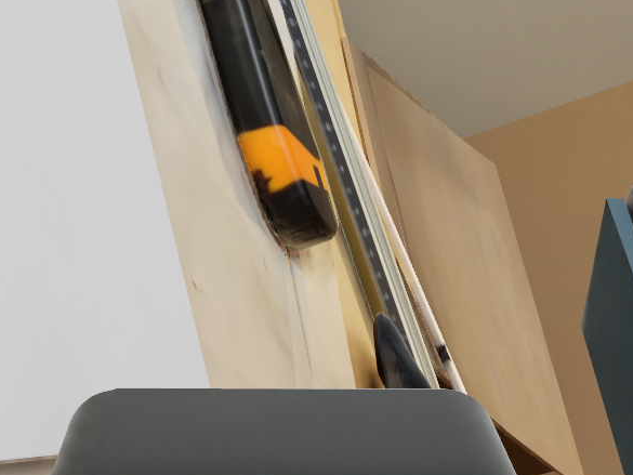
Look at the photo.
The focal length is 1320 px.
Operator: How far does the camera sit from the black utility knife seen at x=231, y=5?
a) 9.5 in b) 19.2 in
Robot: b
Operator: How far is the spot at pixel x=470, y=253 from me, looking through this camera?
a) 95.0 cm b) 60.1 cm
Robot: a
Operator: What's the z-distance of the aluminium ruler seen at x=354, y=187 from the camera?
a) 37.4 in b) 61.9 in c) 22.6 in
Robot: c
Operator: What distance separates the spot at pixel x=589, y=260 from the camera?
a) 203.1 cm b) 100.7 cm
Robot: a
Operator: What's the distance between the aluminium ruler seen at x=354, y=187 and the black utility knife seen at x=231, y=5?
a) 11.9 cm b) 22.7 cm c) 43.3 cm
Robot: a
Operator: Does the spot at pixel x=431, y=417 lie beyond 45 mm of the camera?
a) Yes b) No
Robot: a
